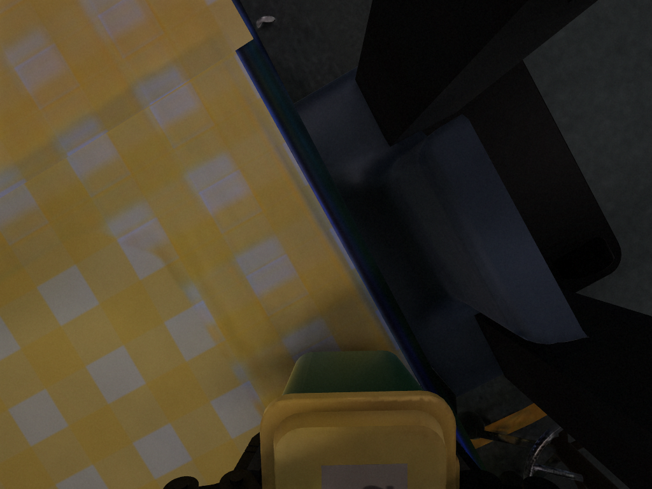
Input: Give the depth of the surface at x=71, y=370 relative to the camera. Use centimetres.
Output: About 22.4 centimetres
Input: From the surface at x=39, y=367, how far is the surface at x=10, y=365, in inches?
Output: About 0.7 inches
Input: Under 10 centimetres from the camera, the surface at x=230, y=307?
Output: No
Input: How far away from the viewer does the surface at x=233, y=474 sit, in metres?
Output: About 0.138 metres
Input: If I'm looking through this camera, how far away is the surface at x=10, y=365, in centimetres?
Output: About 22.4 centimetres
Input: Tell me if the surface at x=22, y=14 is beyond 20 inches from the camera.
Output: No
